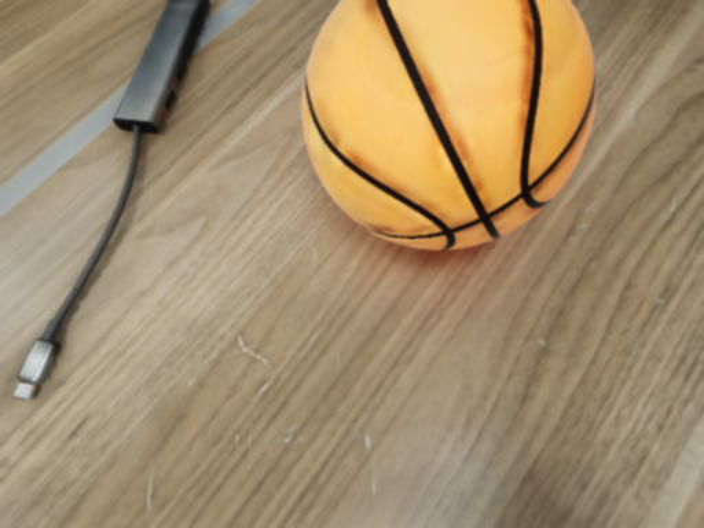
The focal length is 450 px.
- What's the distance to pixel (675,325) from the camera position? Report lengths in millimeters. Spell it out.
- two hundred fourteen millimetres
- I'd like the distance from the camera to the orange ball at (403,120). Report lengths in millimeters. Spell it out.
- one hundred forty-four millimetres
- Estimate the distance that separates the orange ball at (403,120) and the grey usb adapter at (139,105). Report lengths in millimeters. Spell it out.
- one hundred ninety-seven millimetres
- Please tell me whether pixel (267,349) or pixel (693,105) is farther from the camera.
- pixel (693,105)
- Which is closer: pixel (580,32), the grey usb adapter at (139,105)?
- pixel (580,32)
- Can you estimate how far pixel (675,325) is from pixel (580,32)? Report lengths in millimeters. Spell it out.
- one hundred forty-six millimetres
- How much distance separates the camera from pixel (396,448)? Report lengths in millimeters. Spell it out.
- one hundred ninety-eight millimetres
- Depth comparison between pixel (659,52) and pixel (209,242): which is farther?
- pixel (659,52)
